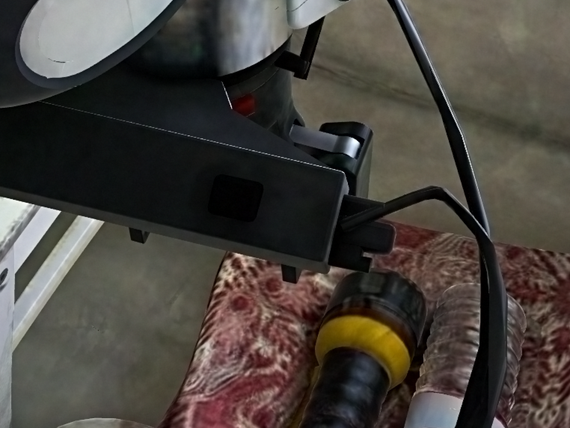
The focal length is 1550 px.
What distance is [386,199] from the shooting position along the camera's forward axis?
3.878 ft

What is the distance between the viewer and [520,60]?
107.3 centimetres

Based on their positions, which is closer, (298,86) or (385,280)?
(385,280)

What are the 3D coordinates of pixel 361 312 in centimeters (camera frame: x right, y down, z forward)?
(4.8, 6.2, 98.0)

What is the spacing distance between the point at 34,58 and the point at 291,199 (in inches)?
4.76

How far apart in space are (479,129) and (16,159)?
1.986ft

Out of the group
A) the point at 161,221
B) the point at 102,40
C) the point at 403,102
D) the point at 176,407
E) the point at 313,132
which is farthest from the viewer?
the point at 403,102

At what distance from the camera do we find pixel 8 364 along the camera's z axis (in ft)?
3.215

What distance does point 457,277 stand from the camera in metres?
1.055

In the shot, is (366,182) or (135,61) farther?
(366,182)

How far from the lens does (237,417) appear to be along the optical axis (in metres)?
0.954

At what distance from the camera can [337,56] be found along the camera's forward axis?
112.2cm

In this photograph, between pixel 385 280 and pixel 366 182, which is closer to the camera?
pixel 366 182

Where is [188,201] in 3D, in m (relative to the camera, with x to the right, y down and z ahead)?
(-0.035, -0.004, 0.554)

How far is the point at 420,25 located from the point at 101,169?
566 mm

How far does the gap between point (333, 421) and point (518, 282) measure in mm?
198

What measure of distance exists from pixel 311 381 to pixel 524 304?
163mm

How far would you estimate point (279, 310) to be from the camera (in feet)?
3.351

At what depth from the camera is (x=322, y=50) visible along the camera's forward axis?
112.4cm

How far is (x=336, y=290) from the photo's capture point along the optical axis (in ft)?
3.336

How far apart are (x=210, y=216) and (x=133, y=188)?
0.100ft

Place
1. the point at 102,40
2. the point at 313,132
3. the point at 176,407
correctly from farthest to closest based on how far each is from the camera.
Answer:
the point at 176,407
the point at 313,132
the point at 102,40

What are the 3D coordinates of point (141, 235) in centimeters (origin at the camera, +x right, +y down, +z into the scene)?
(-6.9, 1.0, 74.4)
